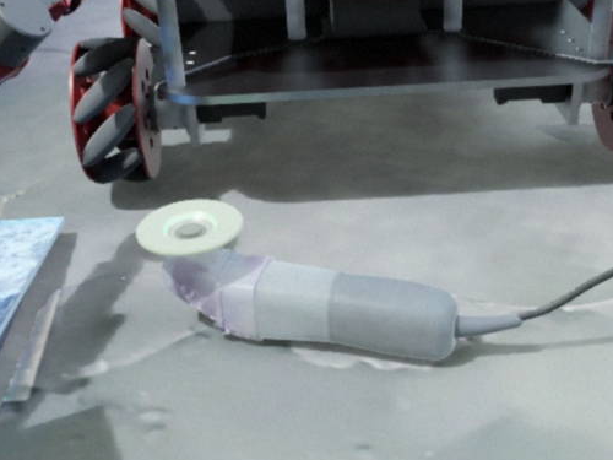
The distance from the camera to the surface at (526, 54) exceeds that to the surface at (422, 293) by 0.23 m.
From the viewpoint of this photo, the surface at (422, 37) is 1.10 m away.
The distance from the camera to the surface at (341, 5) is 1.10 m.
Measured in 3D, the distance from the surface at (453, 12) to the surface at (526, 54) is 0.12 m.
